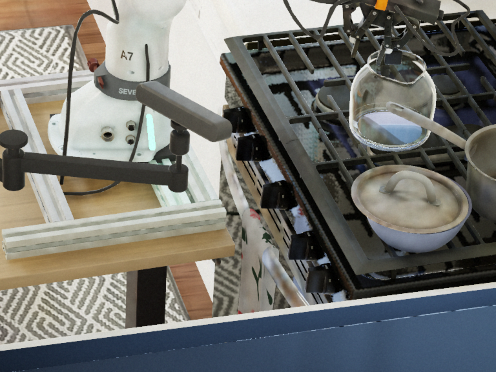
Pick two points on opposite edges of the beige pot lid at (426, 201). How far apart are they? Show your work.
Actual span ≈ 19.2 cm
Endpoints: (351, 187), (468, 210)
Span in pixels = √((468 − 351)² + (210 − 187)²) = 119 px
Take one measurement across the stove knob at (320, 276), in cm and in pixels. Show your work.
Actual span ≈ 5.0 cm
Endpoints: (320, 264), (320, 293)
Span in pixels = 293 − 264 = 29 px
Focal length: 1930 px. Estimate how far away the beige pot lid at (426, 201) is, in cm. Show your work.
Depth = focal length × actual span ÷ span in pixels = 1930 × 19.2 ÷ 119 = 311.4 cm
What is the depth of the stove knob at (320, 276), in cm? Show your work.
Depth = focal length × actual span ÷ span in pixels = 1930 × 5.0 ÷ 29 = 332.8 cm
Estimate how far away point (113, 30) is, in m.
3.300
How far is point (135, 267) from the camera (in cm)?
324.1
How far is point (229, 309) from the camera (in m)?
3.911
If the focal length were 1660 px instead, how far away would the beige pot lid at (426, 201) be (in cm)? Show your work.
Depth = focal length × actual span ÷ span in pixels = 1660 × 19.2 ÷ 119 = 267.8 cm
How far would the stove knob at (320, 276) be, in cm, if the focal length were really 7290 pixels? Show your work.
Depth = focal length × actual span ÷ span in pixels = 7290 × 5.0 ÷ 29 = 1256.9 cm
